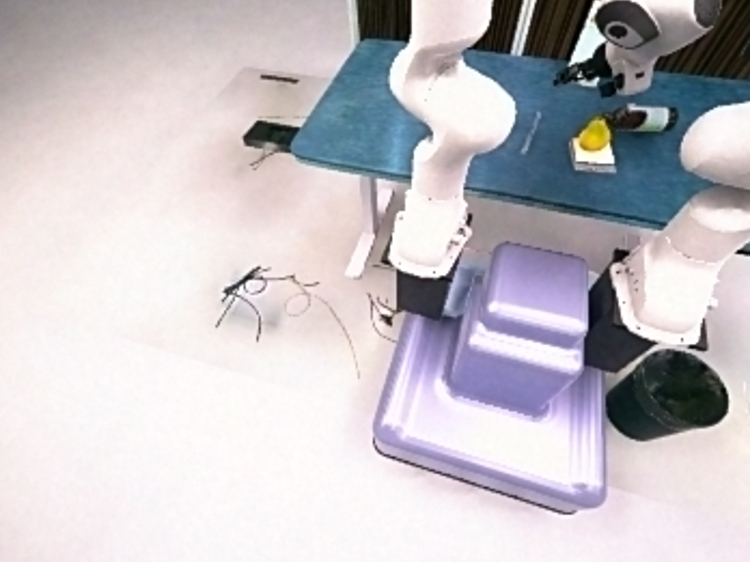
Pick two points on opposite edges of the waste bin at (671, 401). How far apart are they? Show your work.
Actual size ≈ 24.6 cm
Opposite edges: (655, 351), (673, 434)
Size in the image = √((673 − 655)² + (434 − 351)²) = 85 px
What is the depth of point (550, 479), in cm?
94.8
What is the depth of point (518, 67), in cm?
134.2
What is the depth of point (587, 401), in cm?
103.0
